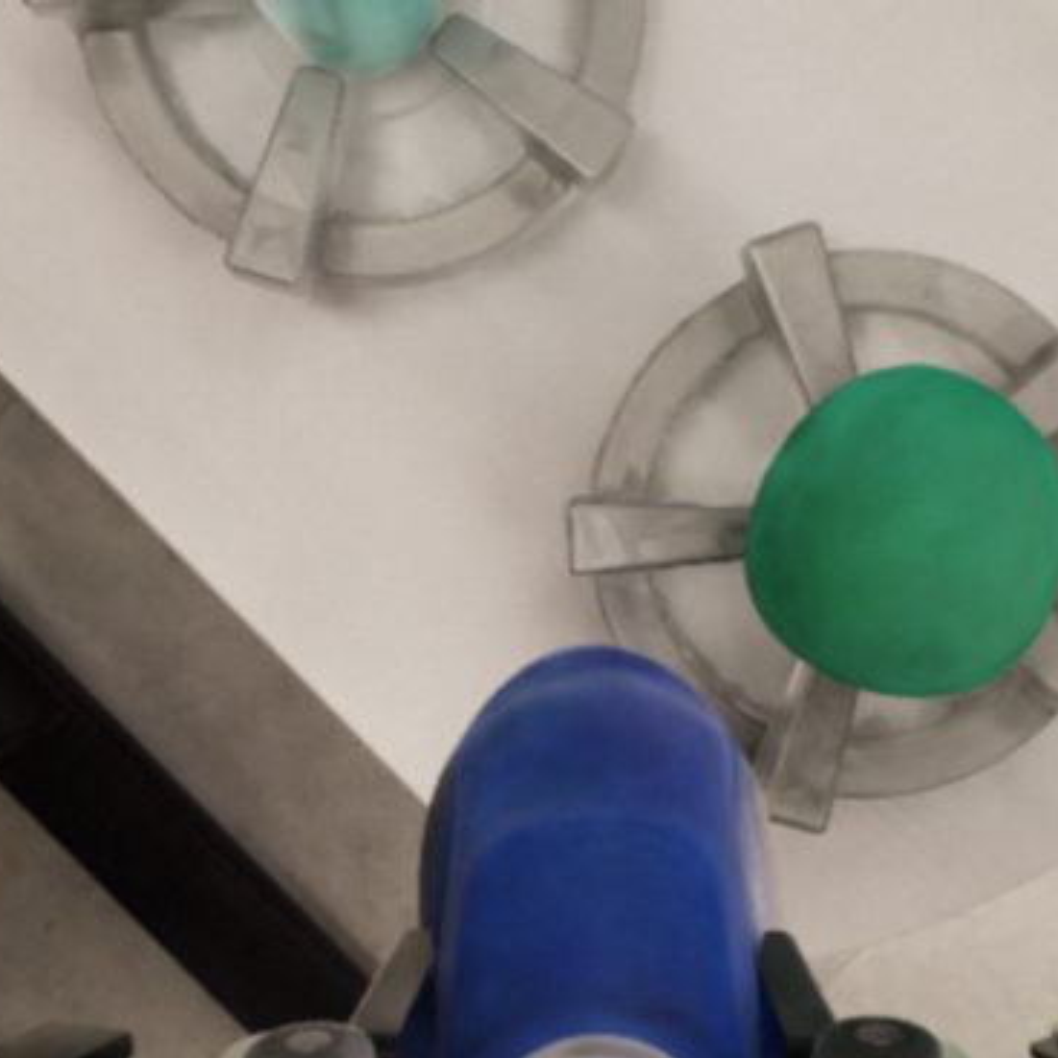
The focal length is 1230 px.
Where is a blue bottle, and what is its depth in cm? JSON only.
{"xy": [609, 869], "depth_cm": 12.7}
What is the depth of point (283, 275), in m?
0.269
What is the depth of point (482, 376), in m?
0.298
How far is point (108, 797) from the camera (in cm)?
71.8
